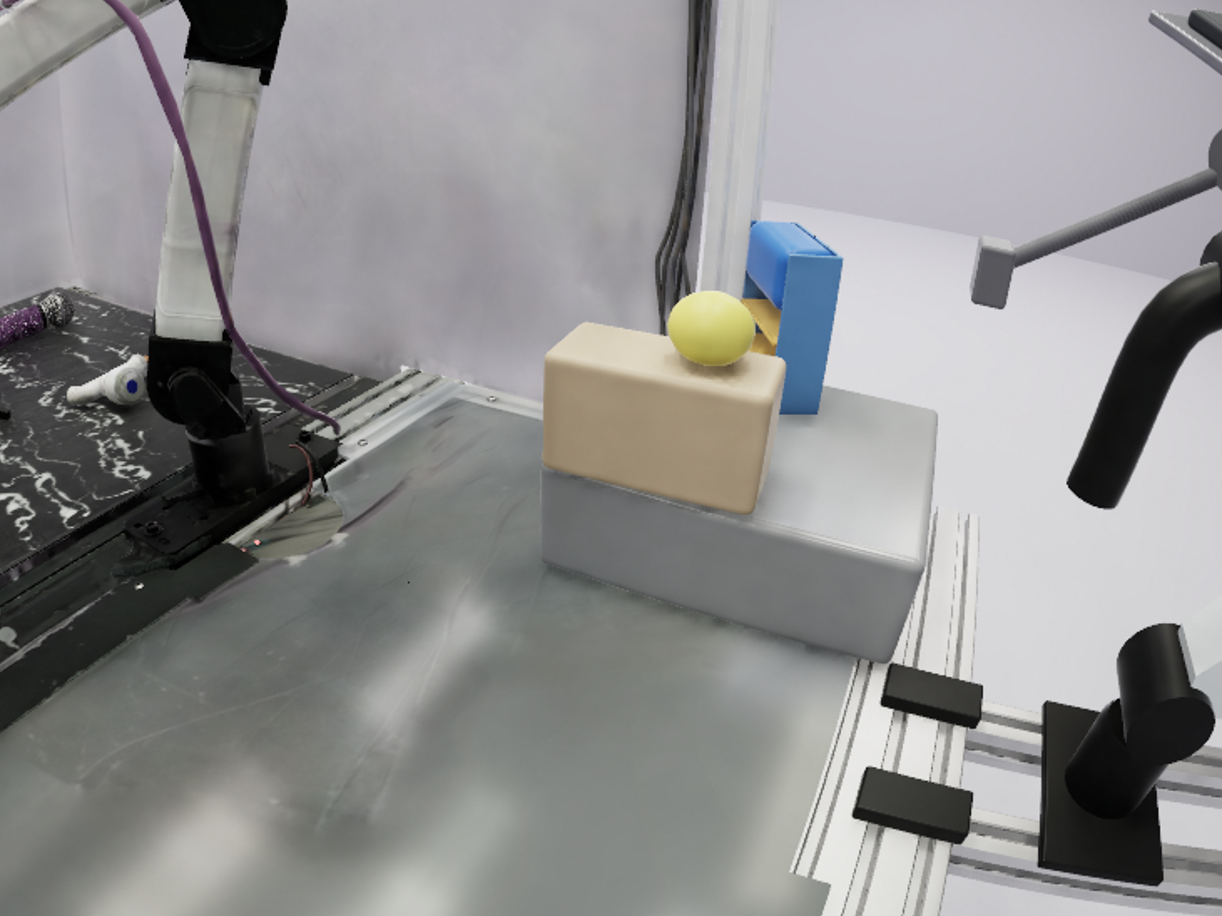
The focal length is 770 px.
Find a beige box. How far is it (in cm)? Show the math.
Position in the image: (631, 418)
Opposite edges: (543, 395), (773, 438)
Span in pixels = √((773 - 543)² + (438 - 395)²) = 234 px
Real span ≈ 14.1 cm
Depth = focal length · real span / span in pixels = 770 · 14.1 / 234 = 46.4 cm
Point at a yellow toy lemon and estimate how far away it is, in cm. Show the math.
Position in the image: (716, 341)
Opposite edges: (668, 328), (755, 328)
Span in pixels = 755 - 668 = 87 px
Real span ≈ 5.0 cm
Depth = focal length · real span / span in pixels = 770 · 5.0 / 87 = 44.3 cm
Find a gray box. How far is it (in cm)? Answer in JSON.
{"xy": [818, 502], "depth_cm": 46.6}
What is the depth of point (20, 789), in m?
0.299
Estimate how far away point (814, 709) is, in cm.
41.1
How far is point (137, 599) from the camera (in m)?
0.457
